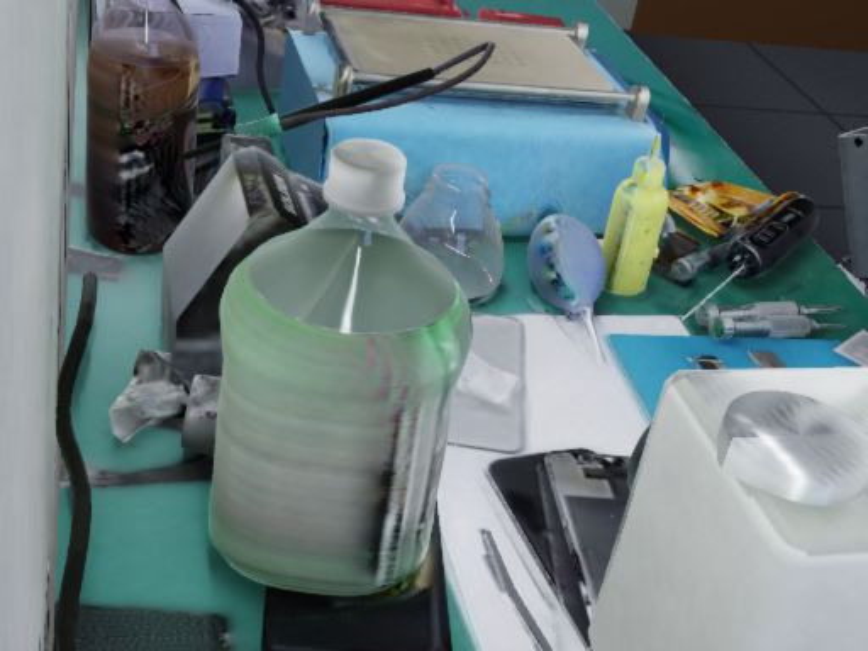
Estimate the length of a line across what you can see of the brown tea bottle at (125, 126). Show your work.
Real size: about 6.5 cm
Opposite edges: (86, 126), (196, 128)
Size in pixels = sqrt((196 - 86)^2 + (128 - 126)^2) = 110 px
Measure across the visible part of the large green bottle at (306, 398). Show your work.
Real size: about 9.6 cm
Opposite edges: (220, 393), (452, 407)
Size in pixels = sqrt((452 - 220)^2 + (407 - 393)^2) = 232 px
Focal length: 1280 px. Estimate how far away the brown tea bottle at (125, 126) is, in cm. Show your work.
Depth = focal length * real size / size in pixels = 1280 * 6.5 / 110 = 75.6 cm
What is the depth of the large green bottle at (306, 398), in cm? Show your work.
Depth = focal length * real size / size in pixels = 1280 * 9.6 / 232 = 53.0 cm
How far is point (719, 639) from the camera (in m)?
0.258
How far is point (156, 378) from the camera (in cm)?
66.5
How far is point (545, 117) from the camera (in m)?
0.873
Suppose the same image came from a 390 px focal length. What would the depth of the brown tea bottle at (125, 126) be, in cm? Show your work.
Depth = focal length * real size / size in pixels = 390 * 6.5 / 110 = 23.0 cm
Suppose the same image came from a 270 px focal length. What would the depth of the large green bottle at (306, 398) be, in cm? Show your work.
Depth = focal length * real size / size in pixels = 270 * 9.6 / 232 = 11.2 cm
